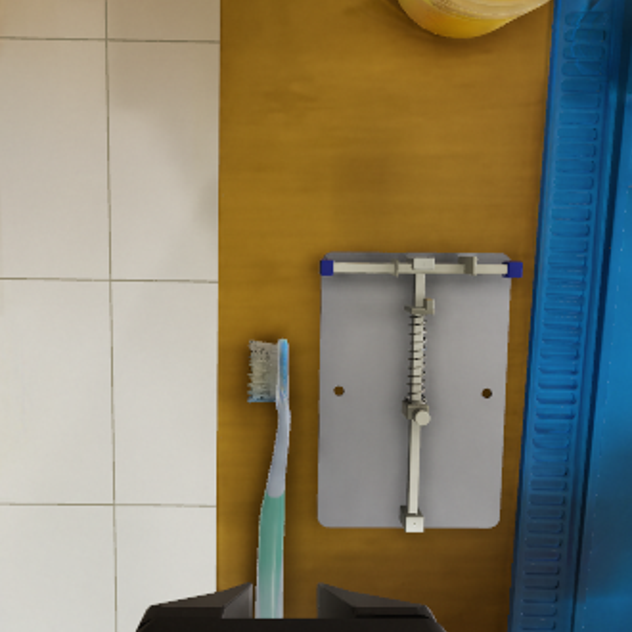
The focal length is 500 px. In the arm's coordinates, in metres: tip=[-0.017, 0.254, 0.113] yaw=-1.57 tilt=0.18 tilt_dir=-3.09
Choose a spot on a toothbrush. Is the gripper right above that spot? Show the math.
Toothbrush: at (270, 571)
Going straight down, the gripper lands at: (282, 551)
Gap right in the picture ≈ -0.006 m
Gap up in the picture ≈ -0.006 m
Picture right, in the arm's axes = (cos(yaw), sin(yaw)) = (cos(-1.57), sin(-1.57)) = (0.001, -1.000)
Picture up, in the arm's axes = (-sin(yaw), cos(yaw)) = (1.000, 0.001)
Move = gap right × picture right + gap up × picture up = -0.006 × (0.001, -1.000) + (-0.006) × (1.000, 0.001) = (-0.006, 0.006) m
New position = tip + move = (-0.017, 0.254) + (-0.006, 0.006) = (-0.023, 0.260) m
Distance to move = √((-0.006)² + 0.006²) = 0.008 m
Lined up (within 0.02 m)? 0.008 < 0.02, so yes
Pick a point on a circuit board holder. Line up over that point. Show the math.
Circuit board holder: at (441, 359)
Going straight down, the gripper lands at: (282, 551)
Gap right in the picture ≈ 0.068 m
Gap up in the picture ≈ 0.082 m
Picture right, in the arm's axes = (cos(yaw), sin(yaw)) = (cos(-1.57), sin(-1.57)) = (0.001, -1.000)
Picture up, in the arm's axes = (-sin(yaw), cos(yaw)) = (1.000, 0.001)
Move = gap right × picture right + gap up × picture up = 0.068 × (0.001, -1.000) + 0.082 × (1.000, 0.001) = (0.082, -0.068) m
New position = tip + move = (-0.017, 0.254) + (0.082, -0.068) = (0.065, 0.186) m
Distance to move = √(0.082² + (-0.068)²) = 0.107 m
Lined up already (within 0.02 m)? 0.107 ≥ 0.02, so no
